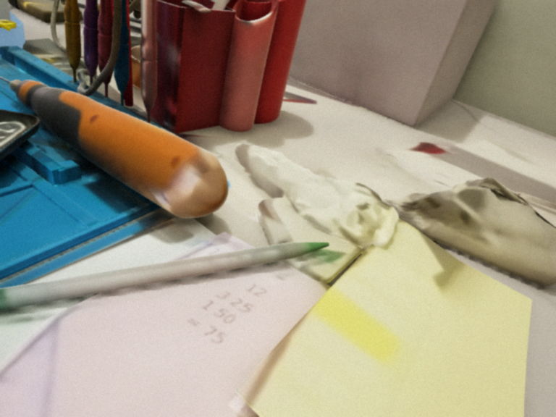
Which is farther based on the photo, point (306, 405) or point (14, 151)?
point (14, 151)

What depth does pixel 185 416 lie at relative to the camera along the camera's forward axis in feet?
0.376

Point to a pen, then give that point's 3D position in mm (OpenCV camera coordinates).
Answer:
(86, 287), at (-68, 28, 139)

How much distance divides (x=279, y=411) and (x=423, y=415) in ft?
0.168

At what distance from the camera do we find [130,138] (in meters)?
0.180

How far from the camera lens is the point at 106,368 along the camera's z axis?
121 mm

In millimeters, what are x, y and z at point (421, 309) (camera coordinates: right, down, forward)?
(64, 45, 175)

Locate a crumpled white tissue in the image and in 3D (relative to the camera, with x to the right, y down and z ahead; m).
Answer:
[355, 201], at (0.042, -0.004, 0.214)

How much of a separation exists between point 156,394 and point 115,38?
0.190 metres

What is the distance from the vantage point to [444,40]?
0.350 metres

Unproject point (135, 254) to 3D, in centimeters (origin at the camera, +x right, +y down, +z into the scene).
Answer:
(-6.0, 1.9, 16.6)

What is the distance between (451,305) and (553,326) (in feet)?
0.176

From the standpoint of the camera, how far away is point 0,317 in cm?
12.9

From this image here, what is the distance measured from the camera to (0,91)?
0.263 m

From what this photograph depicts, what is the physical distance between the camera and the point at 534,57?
47.3 centimetres

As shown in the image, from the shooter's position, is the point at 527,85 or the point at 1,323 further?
the point at 527,85

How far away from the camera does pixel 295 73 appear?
1.446ft

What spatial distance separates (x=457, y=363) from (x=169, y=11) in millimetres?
237

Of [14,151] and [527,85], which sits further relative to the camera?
[527,85]
